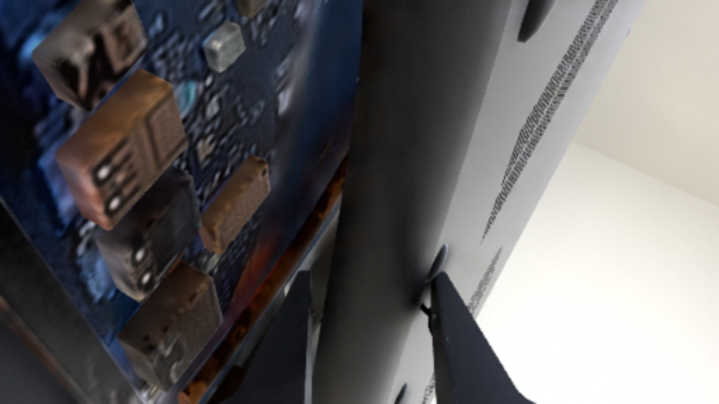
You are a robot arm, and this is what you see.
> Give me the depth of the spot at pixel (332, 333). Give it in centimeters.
Depth: 11cm.
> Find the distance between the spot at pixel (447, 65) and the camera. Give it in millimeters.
Its depth is about 75mm.
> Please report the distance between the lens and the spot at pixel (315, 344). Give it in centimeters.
It's 21cm away.
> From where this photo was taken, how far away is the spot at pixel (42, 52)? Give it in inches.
I'd say 3in.
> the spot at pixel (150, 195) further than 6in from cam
no
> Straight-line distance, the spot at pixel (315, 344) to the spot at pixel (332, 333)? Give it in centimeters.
Best guess: 10cm.
